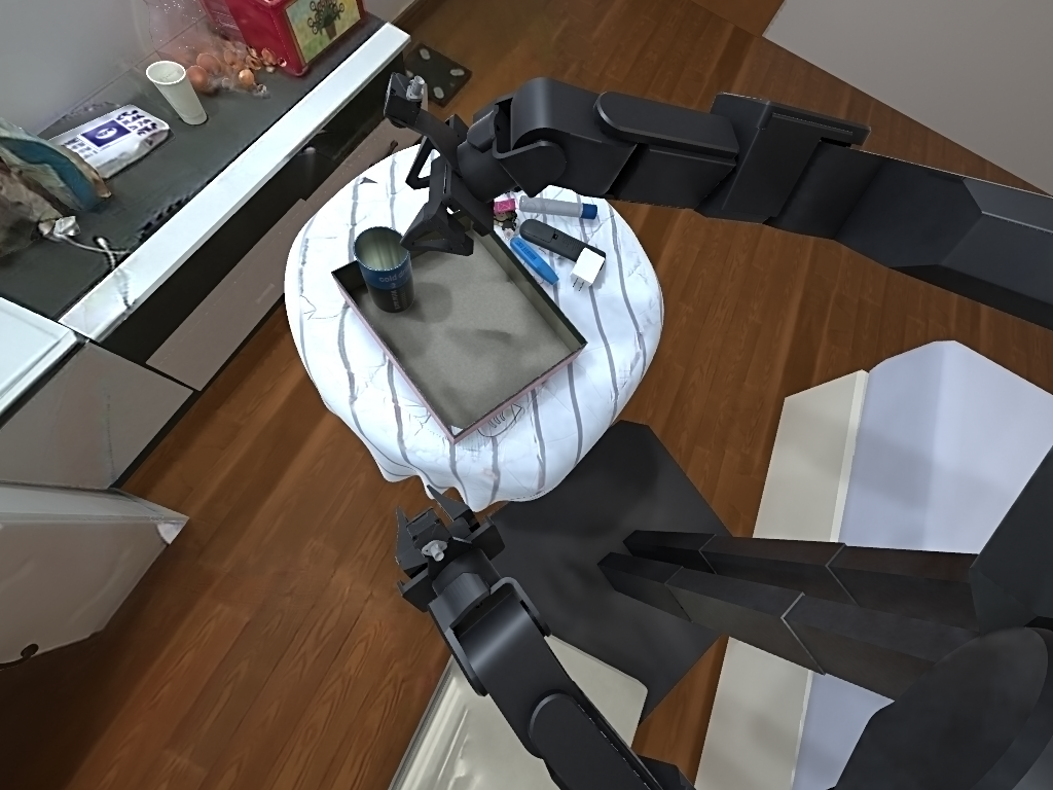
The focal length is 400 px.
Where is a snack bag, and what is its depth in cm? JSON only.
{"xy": [15, 146], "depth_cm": 75.4}
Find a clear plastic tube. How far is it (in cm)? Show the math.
Position in the image: (536, 202)
Edges: (519, 203), (581, 210)
Apparent span = √((581 − 519)² + (210 − 203)²) = 62 px
Actual span ≈ 11.2 cm
Distance = focal length × actual span ÷ apparent span = 400 × 11.2 ÷ 62 = 72.3 cm
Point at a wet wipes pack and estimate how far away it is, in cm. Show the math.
Position in the image: (132, 130)
Edges: (101, 116), (125, 169)
Apparent span = √((125 − 101)² + (169 − 116)²) = 58 px
Actual span ≈ 13.1 cm
Distance = focal length × actual span ÷ apparent span = 400 × 13.1 ÷ 58 = 90.3 cm
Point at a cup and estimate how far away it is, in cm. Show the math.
Position in the image: (379, 253)
Edges: (371, 227), (403, 311)
Apparent span = √((403 − 371)² + (311 − 227)²) = 90 px
Actual span ≈ 12.4 cm
Distance = focal length × actual span ÷ apparent span = 400 × 12.4 ÷ 90 = 55.1 cm
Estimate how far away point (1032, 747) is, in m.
0.124
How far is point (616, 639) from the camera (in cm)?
99.5
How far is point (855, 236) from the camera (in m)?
0.435
